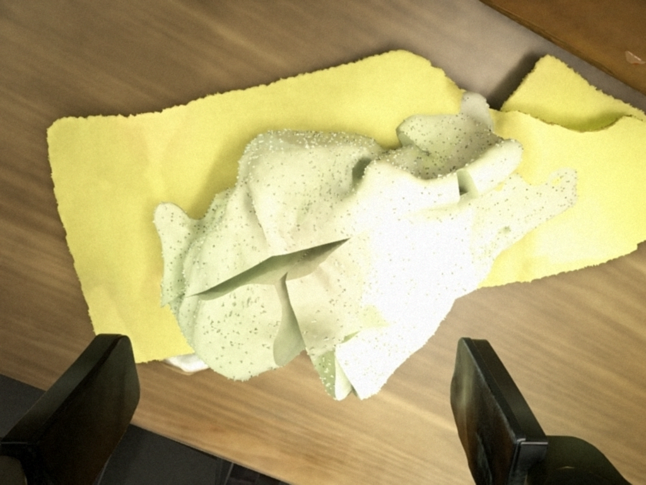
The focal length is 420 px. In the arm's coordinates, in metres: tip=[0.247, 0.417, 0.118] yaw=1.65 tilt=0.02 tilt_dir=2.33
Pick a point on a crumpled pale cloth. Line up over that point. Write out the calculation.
Crumpled pale cloth: at (294, 278)
Where the gripper would land: (303, 241)
Offset right in the picture ~ -0.002 m
Offset up in the picture ~ -0.004 m
Picture right, in the arm's axes = (cos(yaw), sin(yaw)) = (cos(1.65), sin(1.65)) = (-0.079, 0.997)
Picture up, in the arm's axes = (-sin(yaw), cos(yaw)) = (-0.997, -0.079)
Move = offset right * picture right + offset up * picture up = -0.002 * (-0.079, 0.997) + (-0.004) * (-0.997, -0.079) = (0.004, -0.002) m
Goal = tip + move = (0.247, 0.417) + (0.004, -0.002) = (0.251, 0.415) m
Length of the move = sqrt(0.004**2 + (-0.002)**2) = 0.004 m
Lined up already (within 0.02 m)? 0.004 < 0.02, so yes
